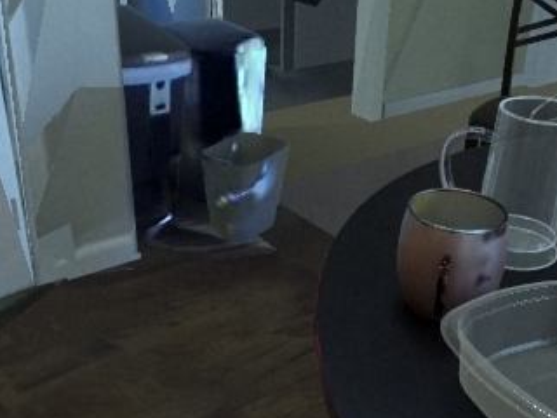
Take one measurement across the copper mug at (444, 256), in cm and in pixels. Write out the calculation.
Actual size ≈ 9.3 cm
Edge pixels: (397, 256), (506, 256)
Size in the image = 506 − 397 = 109 px
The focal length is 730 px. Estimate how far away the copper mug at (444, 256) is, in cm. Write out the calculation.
Depth = focal length × actual size ÷ size in the image = 730 × 9.3 ÷ 109 = 62.3 cm
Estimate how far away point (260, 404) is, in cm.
163.2
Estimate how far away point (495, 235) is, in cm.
60.9
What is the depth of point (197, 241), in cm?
229.4
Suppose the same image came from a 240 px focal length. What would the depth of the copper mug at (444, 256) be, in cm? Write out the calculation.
Depth = focal length × actual size ÷ size in the image = 240 × 9.3 ÷ 109 = 20.5 cm
